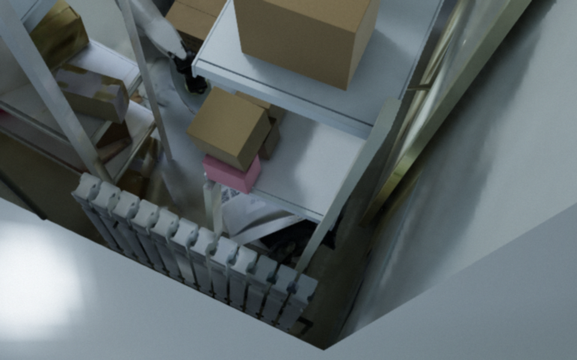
Quick one: the white radiator located at <137, 219> nearer the lens than the spot at pixel <224, 83>? (yes/no)
No.

Given 2 ft, is the spot at pixel <210, 109> nearer the camera than that? (yes/no)
No.

For the spot at pixel <127, 181> and the pink box located at <219, 173>, whose distance to the camera is larger?
The spot at pixel <127, 181>.

So how far is the pink box located at <219, 173> from the white radiator located at <137, 219>? Give it in feet.
~1.3 ft.

distance from camera to the spot at pixel <24, 10>? Give it in feet.
~4.5 ft.

which of the spot at pixel <279, 263> and the spot at pixel <67, 81> does the camera see from farther away
The spot at pixel <279, 263>.

